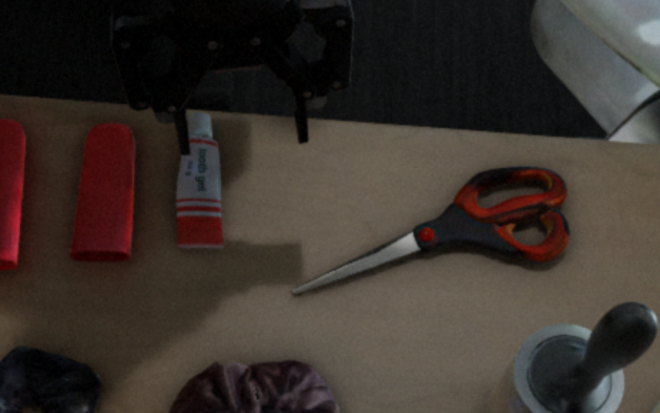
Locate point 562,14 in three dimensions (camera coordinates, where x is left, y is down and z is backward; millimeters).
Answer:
(-254, -210, -1349)

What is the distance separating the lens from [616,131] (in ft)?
3.969

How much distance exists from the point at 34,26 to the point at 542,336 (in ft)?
4.149

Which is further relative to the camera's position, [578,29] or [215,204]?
[578,29]

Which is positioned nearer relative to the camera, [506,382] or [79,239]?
[506,382]

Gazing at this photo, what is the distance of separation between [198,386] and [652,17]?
533mm

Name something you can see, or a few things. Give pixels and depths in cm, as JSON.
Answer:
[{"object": "white lint roller", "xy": [553, 403], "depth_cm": 73.4}, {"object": "scissors", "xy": [469, 228], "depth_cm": 88.5}, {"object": "red case", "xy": [114, 175], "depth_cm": 88.1}, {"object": "mauve scrunchie", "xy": [288, 408], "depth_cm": 82.3}]

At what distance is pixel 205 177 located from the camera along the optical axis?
34.82 inches

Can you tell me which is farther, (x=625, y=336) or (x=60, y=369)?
(x=60, y=369)

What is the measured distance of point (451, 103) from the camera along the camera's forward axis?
5.918ft

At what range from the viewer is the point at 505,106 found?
1.806m

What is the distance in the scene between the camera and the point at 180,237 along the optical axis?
88.1 centimetres

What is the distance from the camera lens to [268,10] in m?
0.681

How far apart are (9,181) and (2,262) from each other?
0.191 ft

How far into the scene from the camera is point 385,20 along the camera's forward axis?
185.7 cm

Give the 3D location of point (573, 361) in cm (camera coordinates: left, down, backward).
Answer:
(-14.3, 9.1, -73.2)

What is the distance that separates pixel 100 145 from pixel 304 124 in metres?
0.195

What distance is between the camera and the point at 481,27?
6.099 feet
